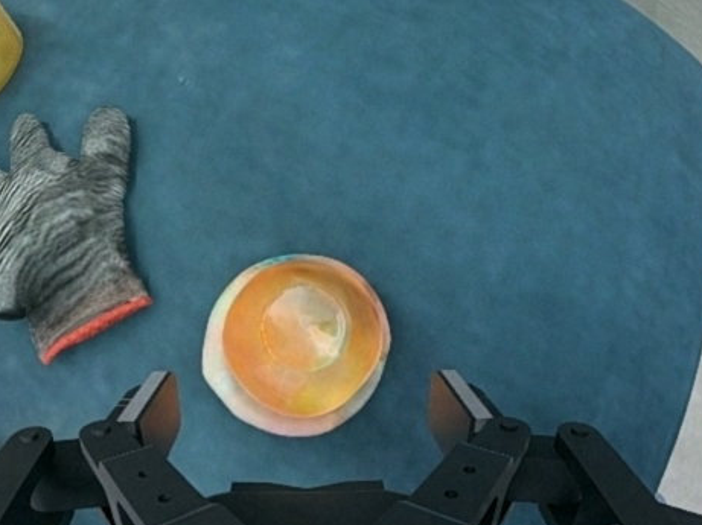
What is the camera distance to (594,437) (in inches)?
3.79

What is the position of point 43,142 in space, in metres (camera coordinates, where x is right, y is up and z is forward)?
(-0.180, 0.075, 0.220)

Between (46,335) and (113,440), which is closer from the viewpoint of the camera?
(113,440)

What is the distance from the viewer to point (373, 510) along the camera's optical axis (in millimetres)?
74

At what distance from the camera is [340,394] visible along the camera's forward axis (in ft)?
0.589

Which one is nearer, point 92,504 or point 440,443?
point 92,504

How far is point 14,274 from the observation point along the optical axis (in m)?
0.174

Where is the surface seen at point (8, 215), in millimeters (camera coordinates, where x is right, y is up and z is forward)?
(-173, 28, 184)

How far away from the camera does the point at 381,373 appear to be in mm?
222

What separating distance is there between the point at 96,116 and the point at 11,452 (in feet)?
0.664

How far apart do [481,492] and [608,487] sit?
31mm

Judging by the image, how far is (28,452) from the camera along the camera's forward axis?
0.078 metres

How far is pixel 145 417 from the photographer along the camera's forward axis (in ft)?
0.346

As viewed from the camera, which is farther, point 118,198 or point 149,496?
point 118,198

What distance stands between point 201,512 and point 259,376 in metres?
0.113

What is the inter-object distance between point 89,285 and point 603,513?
22.9cm

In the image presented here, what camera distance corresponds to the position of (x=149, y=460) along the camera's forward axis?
0.249 ft
